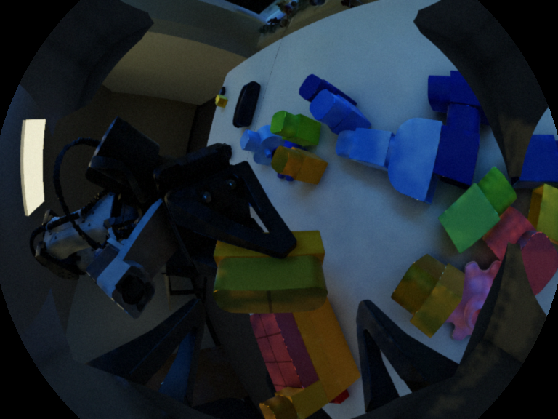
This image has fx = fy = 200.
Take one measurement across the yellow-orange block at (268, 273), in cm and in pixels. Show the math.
Actual size: about 5.6 cm
Edge pixels: (215, 276), (323, 270)
Apparent size = sqrt((323 - 215)^2 + (276 - 270)^2) = 108 px
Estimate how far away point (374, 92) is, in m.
0.18
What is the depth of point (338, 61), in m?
0.21
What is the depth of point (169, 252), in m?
0.15
